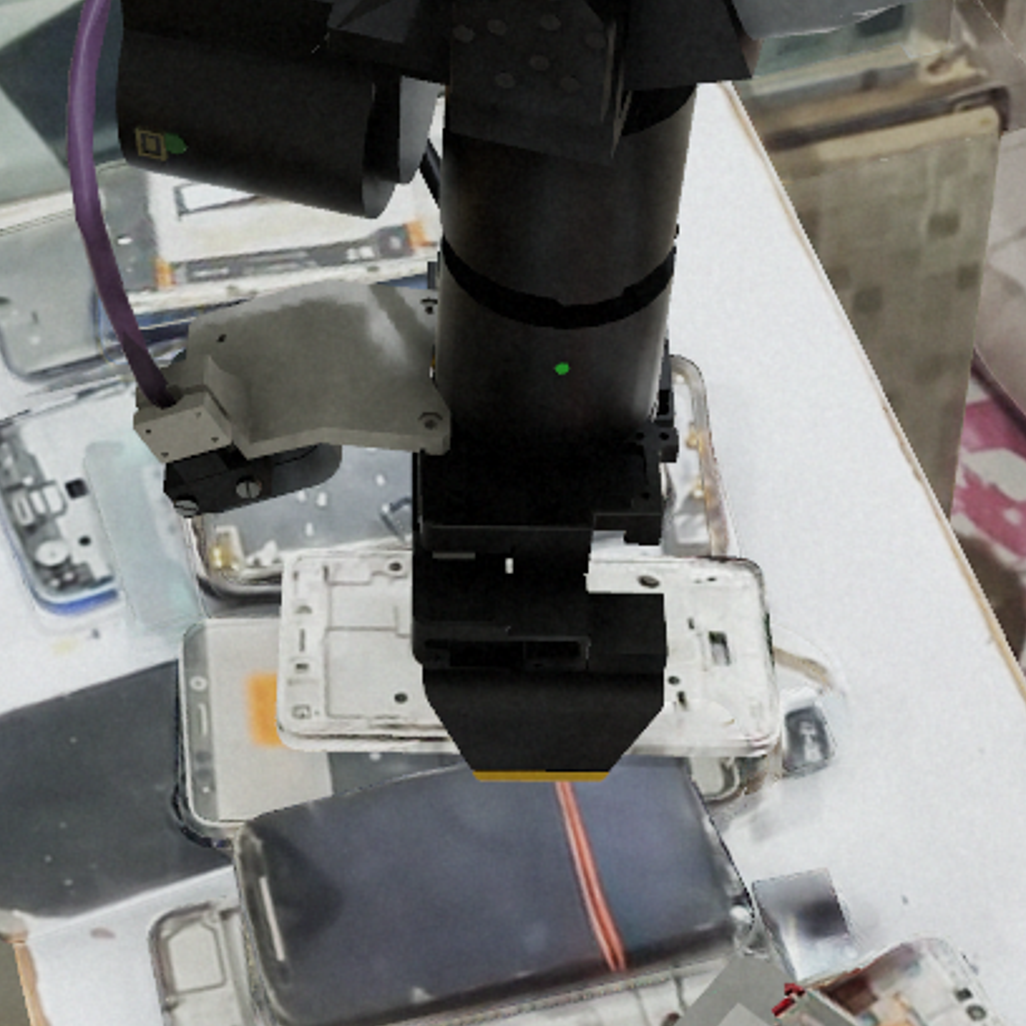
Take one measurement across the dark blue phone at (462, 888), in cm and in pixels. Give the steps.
True span ≈ 13.3 cm
Endpoints: (249, 937), (718, 830)
Apparent span = √((718 - 249)² + (937 - 830)²) = 481 px
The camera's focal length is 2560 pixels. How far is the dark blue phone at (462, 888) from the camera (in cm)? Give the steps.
Depth = focal length · true span / apparent span = 2560 · 13.3 / 481 = 70.8 cm
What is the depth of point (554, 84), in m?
0.511
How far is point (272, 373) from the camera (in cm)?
64.8
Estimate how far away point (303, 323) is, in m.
0.655
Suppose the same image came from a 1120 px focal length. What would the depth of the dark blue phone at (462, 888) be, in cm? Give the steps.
Depth = focal length · true span / apparent span = 1120 · 13.3 / 481 = 31.0 cm
